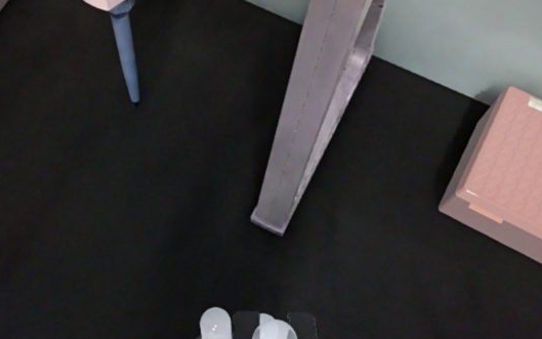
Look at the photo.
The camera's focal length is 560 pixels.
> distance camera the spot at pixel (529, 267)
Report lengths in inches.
The image puts the spot at pixel (529, 267) at a depth of 15.7 in.
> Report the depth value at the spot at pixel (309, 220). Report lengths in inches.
From the viewpoint of this photo, the spot at pixel (309, 220) is 15.8 in away.
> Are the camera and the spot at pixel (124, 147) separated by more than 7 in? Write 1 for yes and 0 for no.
1
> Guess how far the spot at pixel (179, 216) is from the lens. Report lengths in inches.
From the lens, the spot at pixel (179, 216) is about 15.7 in away.
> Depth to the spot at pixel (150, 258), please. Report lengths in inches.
Seen from the camera, the spot at pixel (150, 258) lies at a depth of 15.3 in.
